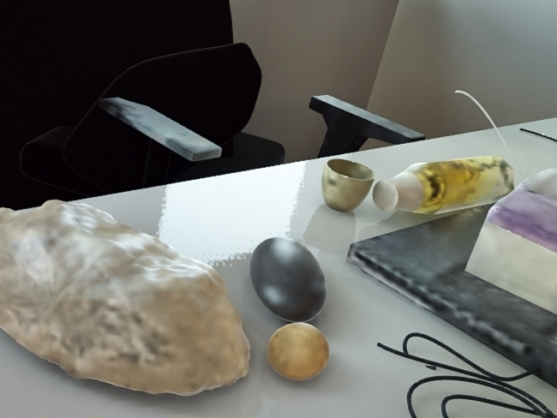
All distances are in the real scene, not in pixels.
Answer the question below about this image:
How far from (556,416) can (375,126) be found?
2.572ft

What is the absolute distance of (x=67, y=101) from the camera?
1.48 meters

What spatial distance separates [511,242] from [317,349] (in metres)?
0.22

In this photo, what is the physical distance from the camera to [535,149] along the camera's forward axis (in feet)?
3.78

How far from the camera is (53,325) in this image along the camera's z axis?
39.9 centimetres

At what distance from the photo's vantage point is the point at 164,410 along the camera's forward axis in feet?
1.34

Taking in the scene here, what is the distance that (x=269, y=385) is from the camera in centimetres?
45.1

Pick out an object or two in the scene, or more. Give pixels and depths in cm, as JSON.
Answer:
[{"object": "tea cup", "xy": [339, 187], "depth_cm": 71.0}]

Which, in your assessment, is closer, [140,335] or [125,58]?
[140,335]

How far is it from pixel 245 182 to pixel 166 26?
32.38 inches

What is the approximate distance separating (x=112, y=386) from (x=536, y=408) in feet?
0.94

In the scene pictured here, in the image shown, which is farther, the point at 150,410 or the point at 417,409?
the point at 417,409

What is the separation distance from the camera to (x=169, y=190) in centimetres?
68.2

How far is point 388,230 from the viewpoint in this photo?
719mm

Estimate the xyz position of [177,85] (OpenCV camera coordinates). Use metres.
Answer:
(-0.182, -0.224, 1.267)

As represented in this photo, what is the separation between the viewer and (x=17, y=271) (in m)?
0.41

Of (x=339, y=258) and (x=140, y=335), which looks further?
(x=339, y=258)

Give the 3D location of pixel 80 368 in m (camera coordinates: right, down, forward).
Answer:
(-0.114, 0.093, 0.401)
